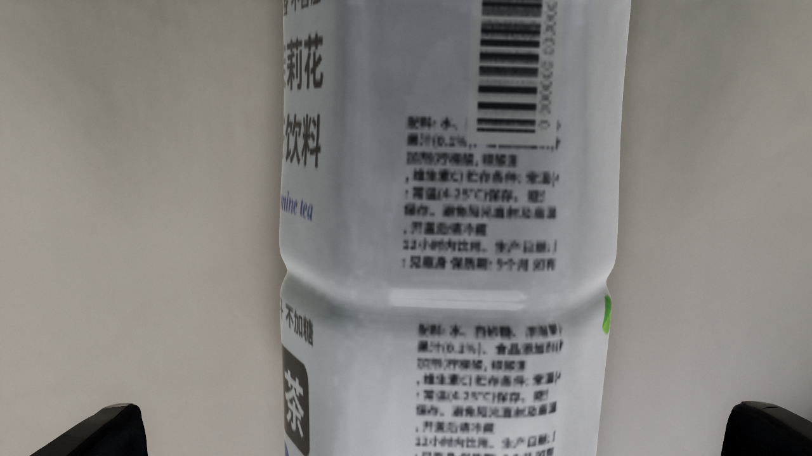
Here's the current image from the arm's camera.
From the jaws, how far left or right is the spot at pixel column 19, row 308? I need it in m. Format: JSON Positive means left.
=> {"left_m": 0.102}
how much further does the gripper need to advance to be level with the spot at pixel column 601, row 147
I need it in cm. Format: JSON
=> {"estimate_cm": 1.1}
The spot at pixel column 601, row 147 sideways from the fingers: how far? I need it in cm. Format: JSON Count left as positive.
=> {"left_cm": -2.7}
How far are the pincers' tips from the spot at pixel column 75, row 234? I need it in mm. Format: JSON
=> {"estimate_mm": 106}
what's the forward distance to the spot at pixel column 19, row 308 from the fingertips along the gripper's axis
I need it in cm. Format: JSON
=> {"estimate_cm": 5.5}
